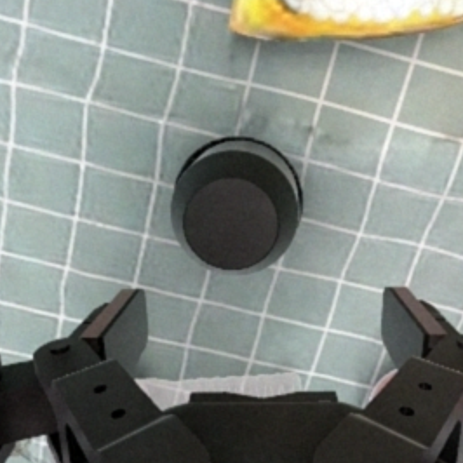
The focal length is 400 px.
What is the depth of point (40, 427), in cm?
9.7
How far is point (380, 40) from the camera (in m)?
0.25
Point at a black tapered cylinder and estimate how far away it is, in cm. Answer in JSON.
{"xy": [237, 235], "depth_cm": 20.5}
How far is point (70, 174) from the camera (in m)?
0.27
